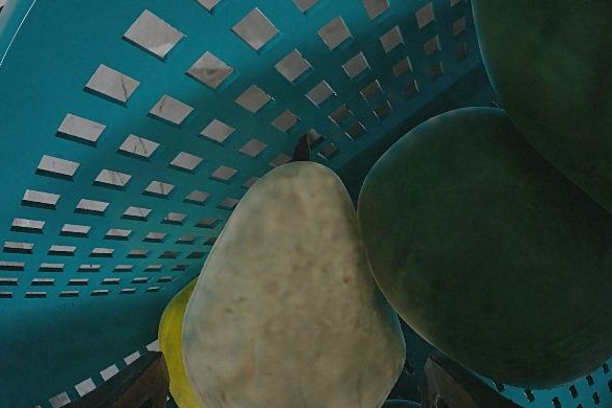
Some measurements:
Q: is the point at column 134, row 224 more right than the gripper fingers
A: Nope
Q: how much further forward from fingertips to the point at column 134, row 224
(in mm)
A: 5 mm
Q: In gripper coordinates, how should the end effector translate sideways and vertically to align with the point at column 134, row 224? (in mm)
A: 42 mm left and 50 mm up
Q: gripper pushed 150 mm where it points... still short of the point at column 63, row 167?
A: Nope
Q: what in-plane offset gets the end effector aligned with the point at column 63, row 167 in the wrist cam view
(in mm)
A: 162 mm left and 39 mm up
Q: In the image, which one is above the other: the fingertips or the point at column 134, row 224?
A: The point at column 134, row 224
